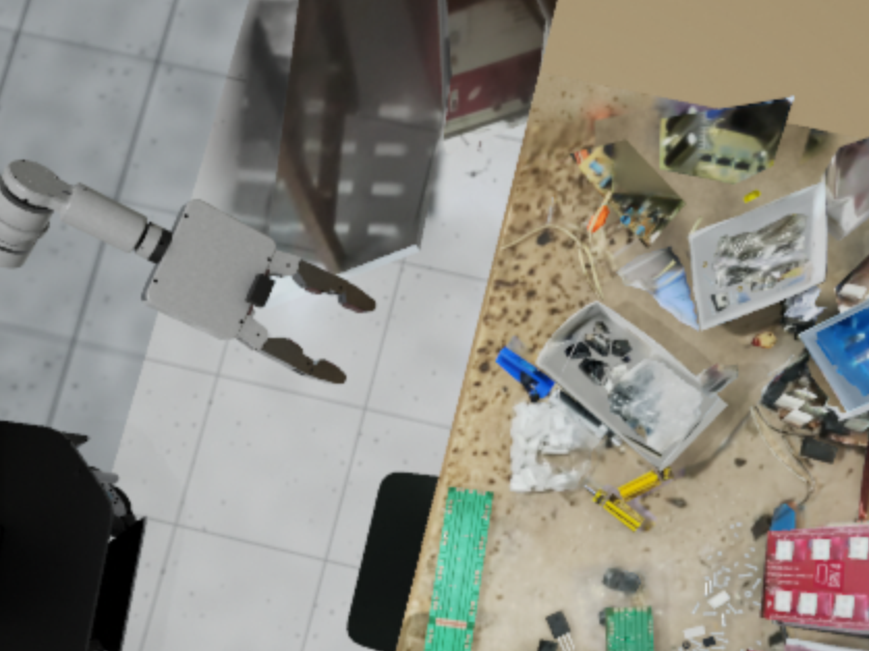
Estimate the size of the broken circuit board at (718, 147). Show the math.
Real span ≈ 14.4 cm
Opposite edges: (659, 157), (781, 137)
Apparent span = √((781 - 659)² + (157 - 137)²) = 124 px
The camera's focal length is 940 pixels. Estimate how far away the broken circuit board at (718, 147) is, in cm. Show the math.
Distance from the camera = focal length · real span / apparent span = 940 · 14.4 / 124 = 109.2 cm
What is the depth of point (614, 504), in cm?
103.3
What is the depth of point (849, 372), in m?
1.028
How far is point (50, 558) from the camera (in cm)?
154.9
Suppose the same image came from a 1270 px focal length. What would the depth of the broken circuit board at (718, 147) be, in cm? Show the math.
Distance from the camera = focal length · real span / apparent span = 1270 · 14.4 / 124 = 147.5 cm
